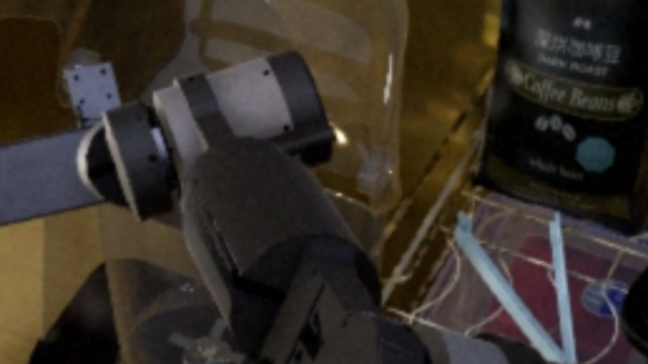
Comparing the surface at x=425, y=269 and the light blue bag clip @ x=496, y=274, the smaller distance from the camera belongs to the light blue bag clip @ x=496, y=274.
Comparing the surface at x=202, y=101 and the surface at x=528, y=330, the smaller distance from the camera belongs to the surface at x=202, y=101.
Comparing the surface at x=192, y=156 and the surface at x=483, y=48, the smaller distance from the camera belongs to the surface at x=192, y=156.
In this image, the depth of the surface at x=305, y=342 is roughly 3 feet.
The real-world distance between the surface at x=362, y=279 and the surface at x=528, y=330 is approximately 2 feet.
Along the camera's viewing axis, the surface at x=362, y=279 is 3 feet out.
